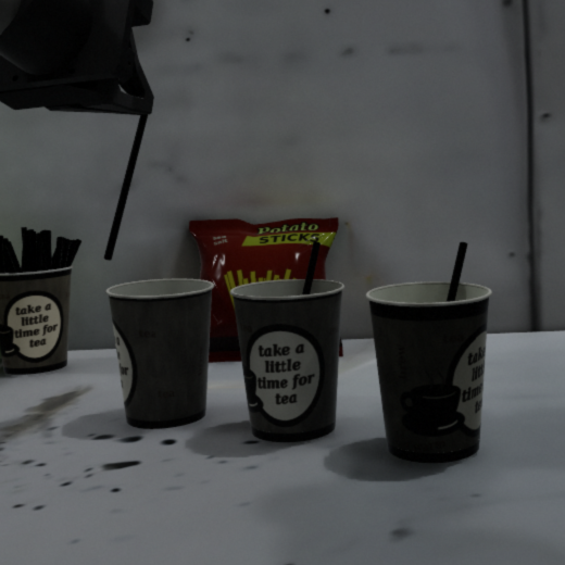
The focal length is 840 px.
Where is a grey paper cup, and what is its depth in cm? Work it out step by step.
Position in the image: (17, 306)
Endpoints: (28, 271), (36, 373)
Span in pixels = sqrt((36 - 28)^2 + (373 - 271)^2) = 102 px
Physical span: about 8.9 cm
Depth = focal length * physical span / span in pixels = 840 * 8.9 / 102 = 73.3 cm
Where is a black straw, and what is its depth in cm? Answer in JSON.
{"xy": [122, 195], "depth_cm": 54.9}
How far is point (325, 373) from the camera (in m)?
0.499
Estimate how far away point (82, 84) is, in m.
0.493
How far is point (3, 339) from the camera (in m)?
0.717
